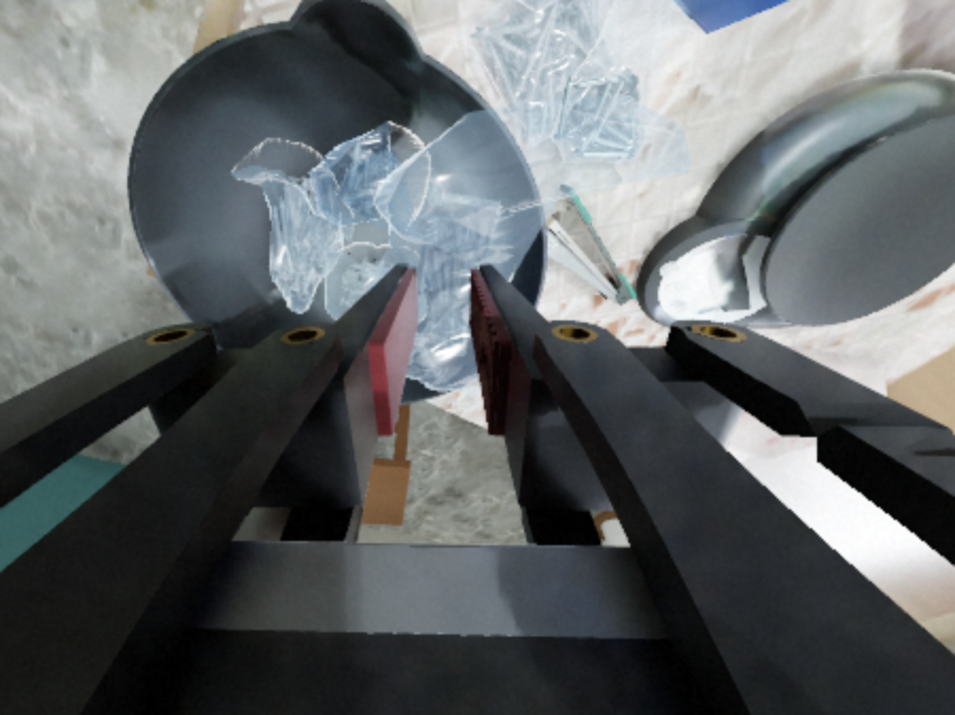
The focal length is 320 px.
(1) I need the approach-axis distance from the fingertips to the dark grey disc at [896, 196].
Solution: 7.1 cm
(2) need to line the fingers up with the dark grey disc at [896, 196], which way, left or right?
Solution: right
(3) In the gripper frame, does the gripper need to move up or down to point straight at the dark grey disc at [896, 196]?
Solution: up
